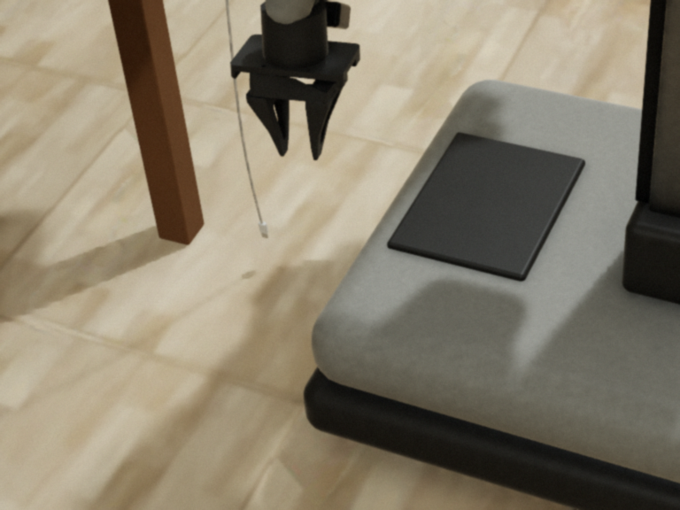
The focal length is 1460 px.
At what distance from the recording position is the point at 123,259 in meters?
1.808

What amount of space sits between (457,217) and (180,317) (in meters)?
0.388

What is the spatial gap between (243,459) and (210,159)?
1.707 feet

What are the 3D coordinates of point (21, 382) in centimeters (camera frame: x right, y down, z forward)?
(-36.3, 14.5, 166.7)

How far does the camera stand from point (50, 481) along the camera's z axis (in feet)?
5.104

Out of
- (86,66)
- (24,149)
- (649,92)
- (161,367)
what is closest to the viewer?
(649,92)

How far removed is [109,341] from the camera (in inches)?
67.11

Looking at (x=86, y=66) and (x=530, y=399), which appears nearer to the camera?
(x=530, y=399)

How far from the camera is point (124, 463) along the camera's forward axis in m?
1.566

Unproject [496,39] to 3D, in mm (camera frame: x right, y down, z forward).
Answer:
(224, -309, 2097)

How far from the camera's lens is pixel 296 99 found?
4.157 feet

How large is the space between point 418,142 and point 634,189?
0.452 m

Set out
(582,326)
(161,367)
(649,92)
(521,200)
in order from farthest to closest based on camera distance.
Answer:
(161,367)
(521,200)
(582,326)
(649,92)

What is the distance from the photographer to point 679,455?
1313 millimetres

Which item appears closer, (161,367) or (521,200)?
(521,200)

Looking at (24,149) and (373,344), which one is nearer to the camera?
(373,344)

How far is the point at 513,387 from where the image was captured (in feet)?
4.480

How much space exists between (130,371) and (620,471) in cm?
58.4

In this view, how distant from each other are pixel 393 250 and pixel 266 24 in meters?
0.339

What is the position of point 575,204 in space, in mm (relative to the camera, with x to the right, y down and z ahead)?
(247, -52, 1531)

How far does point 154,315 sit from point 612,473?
60.7 centimetres

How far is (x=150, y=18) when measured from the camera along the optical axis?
5.267ft

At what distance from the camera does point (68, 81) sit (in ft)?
6.899
